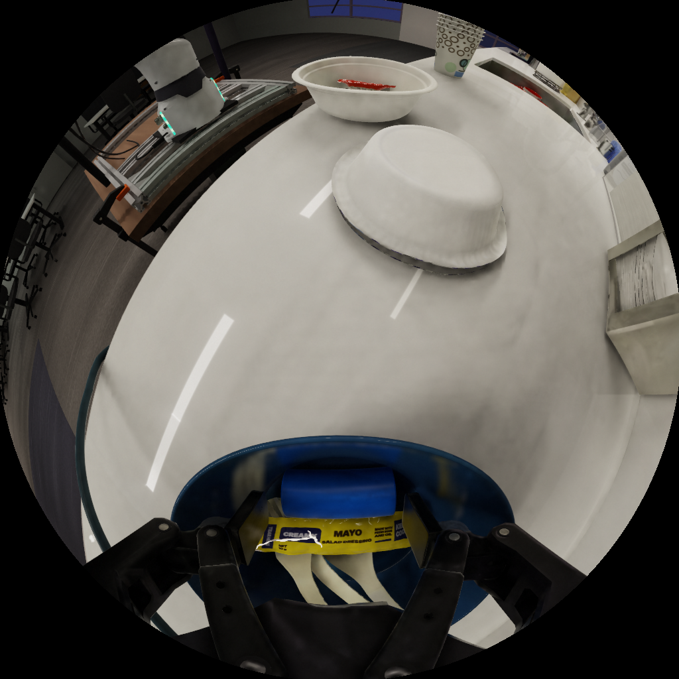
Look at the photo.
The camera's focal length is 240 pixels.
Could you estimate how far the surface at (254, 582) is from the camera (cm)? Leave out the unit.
9.0
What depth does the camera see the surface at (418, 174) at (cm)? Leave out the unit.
11.3
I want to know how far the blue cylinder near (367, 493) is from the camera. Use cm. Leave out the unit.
10.2
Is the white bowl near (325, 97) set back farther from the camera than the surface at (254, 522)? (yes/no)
Yes
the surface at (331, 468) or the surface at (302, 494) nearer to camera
surface at (302, 494)
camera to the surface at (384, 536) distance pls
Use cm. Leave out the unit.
10.2
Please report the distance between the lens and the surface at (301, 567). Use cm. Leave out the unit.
9.2
